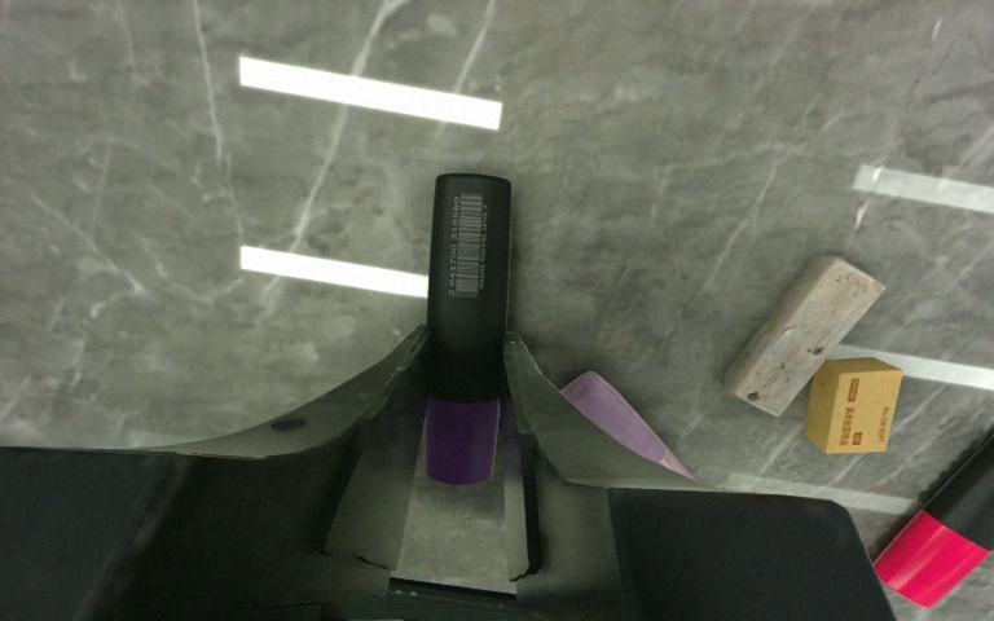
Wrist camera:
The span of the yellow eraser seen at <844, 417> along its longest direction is 3.5 cm.
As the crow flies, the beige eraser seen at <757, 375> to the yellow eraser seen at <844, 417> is 3.6 cm.
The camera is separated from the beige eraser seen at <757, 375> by 14.2 cm.
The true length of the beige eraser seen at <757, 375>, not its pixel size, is 5.5 cm.
